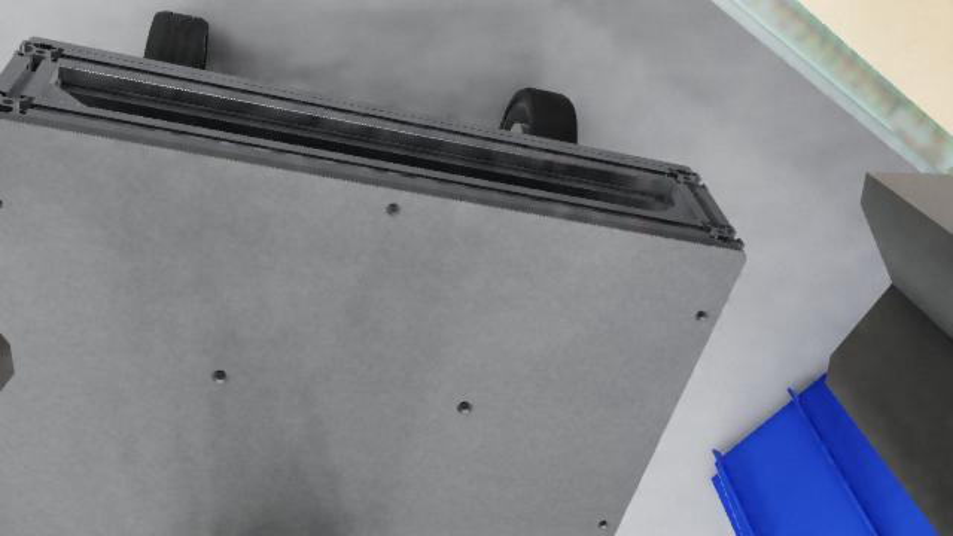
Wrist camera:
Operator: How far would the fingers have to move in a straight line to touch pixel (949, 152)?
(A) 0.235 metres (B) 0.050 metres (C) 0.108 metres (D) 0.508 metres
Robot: A
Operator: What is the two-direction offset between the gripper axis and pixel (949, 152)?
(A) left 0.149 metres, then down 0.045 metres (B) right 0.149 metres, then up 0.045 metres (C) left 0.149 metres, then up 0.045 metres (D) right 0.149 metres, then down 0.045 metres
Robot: D
